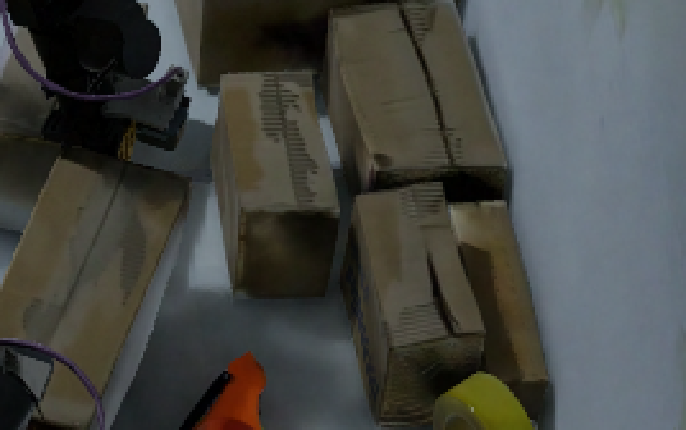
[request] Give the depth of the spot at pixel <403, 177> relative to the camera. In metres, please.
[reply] roughly 2.74 m
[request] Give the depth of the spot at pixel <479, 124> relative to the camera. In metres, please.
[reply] roughly 2.78 m
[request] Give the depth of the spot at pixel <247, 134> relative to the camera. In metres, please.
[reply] roughly 2.71 m
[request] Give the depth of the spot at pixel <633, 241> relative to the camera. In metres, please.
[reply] roughly 2.32 m
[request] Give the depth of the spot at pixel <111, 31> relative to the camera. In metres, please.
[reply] roughly 2.46 m
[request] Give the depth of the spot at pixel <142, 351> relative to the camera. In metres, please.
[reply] roughly 2.58 m
